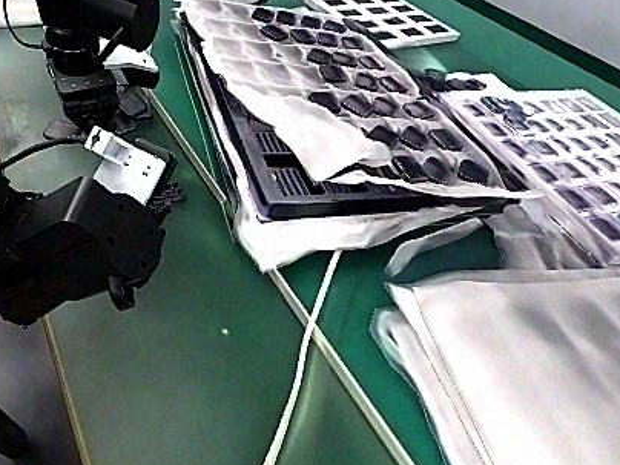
**Question:** depth from camera for the surface at x=600, y=223
**Answer:** 65.6 centimetres

**Question:** depth from camera for the surface at x=203, y=48
**Answer:** 54.6 centimetres

**Question:** depth from camera for the surface at x=323, y=89
**Answer:** 59.9 centimetres

**Question:** depth from camera for the surface at x=361, y=238
**Answer:** 47.5 centimetres

**Question:** depth from camera for the surface at x=408, y=123
**Answer:** 62.3 centimetres

**Question:** depth from camera for the surface at x=540, y=344
**Answer:** 45.2 centimetres

**Question:** How far is the surface at x=408, y=123 away from the surface at x=203, y=48?
**Answer:** 33.5 centimetres

